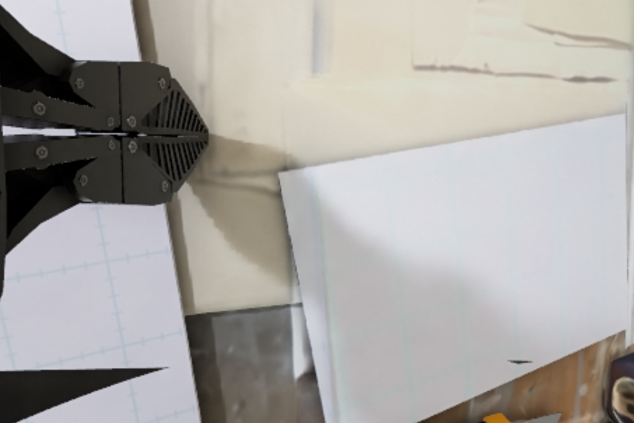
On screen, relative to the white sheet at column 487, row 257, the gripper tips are higher.
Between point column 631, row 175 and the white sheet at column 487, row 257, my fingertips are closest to the white sheet at column 487, row 257.
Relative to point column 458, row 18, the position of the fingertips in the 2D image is lower.
